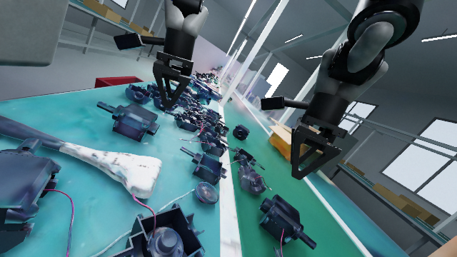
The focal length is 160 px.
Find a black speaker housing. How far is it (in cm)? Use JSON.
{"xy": [255, 187], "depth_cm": 40.5}
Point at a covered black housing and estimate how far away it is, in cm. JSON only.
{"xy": [128, 117], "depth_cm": 30.9}
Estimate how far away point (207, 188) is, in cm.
30.7
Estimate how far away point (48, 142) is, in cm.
21.1
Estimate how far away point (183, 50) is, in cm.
31.2
